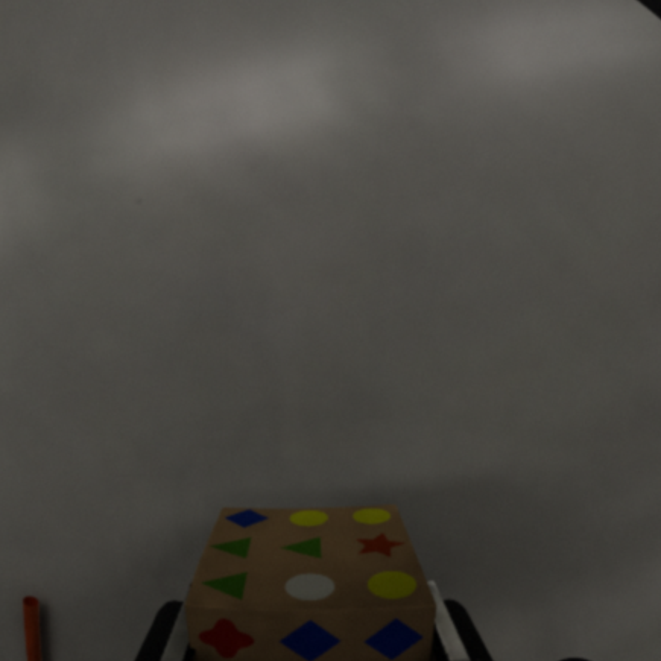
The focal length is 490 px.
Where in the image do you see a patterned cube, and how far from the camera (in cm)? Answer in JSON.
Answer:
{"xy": [325, 614], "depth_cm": 9.0}

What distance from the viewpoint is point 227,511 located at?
0.14 m

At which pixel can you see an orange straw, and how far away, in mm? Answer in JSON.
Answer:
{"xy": [31, 602], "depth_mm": 183}

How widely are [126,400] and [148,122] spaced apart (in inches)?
4.31

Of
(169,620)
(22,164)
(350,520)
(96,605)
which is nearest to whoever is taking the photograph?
(169,620)

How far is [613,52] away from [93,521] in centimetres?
31.5

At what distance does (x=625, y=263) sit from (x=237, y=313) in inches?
6.44

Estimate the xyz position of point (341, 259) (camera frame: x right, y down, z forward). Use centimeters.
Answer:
(0.4, -2.6, 17.6)

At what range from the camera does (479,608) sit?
19.5 cm

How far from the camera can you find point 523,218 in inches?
7.03

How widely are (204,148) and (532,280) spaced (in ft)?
0.45

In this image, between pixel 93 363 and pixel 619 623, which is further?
pixel 619 623

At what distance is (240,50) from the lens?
16.6cm

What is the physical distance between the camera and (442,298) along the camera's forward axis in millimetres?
180

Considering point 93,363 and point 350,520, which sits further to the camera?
point 93,363

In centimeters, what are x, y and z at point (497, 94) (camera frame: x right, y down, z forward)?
(7.0, -9.4, 17.3)

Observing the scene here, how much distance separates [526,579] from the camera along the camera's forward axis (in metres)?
0.20

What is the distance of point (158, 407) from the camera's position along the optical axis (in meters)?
0.18

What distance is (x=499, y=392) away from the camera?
0.605ft
